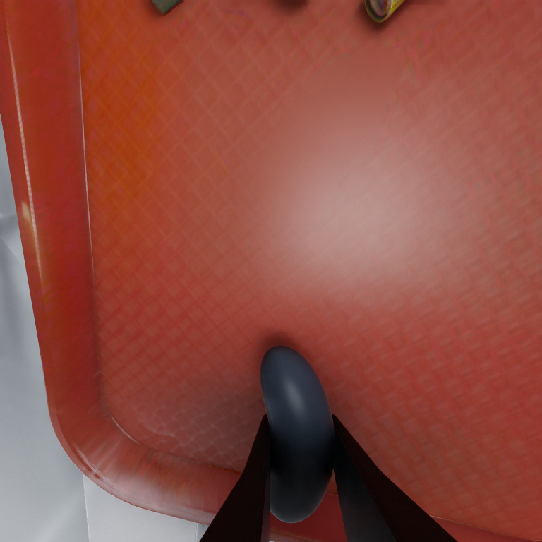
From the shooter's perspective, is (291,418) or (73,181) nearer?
(291,418)

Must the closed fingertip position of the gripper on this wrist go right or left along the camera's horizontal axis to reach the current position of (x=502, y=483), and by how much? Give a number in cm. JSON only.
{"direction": "right", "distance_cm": 9.8}

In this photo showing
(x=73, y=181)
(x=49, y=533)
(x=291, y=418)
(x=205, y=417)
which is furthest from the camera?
(x=49, y=533)

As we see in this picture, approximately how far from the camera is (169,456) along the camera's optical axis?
0.12m

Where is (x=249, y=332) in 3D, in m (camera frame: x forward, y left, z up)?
(0.098, 0.010, -0.030)

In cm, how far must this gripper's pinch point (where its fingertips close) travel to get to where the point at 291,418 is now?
2.6

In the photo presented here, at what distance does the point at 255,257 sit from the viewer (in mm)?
91

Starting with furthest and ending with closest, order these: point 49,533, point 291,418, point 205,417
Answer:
point 49,533, point 205,417, point 291,418

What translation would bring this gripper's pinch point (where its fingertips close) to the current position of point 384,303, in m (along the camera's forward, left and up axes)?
(0.003, -0.036, 0.052)

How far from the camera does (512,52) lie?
67 millimetres

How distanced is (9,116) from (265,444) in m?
0.15

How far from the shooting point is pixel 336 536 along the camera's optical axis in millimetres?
101

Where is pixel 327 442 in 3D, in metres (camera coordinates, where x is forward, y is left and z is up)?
(0.070, -0.020, -0.059)

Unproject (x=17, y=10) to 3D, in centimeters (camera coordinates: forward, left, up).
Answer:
(7.2, 9.0, 9.3)

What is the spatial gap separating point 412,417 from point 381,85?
14.1cm

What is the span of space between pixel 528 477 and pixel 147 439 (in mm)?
196

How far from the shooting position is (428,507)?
104 mm

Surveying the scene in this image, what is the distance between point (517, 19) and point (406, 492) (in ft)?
0.65

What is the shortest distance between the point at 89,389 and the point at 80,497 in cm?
12.4

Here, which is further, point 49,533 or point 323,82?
point 49,533

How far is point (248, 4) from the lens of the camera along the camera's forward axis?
73 millimetres

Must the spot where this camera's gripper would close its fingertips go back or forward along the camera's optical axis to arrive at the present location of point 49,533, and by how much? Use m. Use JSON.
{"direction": "forward", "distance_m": 0.085}

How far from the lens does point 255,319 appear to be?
9.6 centimetres

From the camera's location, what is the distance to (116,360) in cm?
11.2

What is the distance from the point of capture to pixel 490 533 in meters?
0.10

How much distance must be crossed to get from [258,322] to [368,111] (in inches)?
3.79
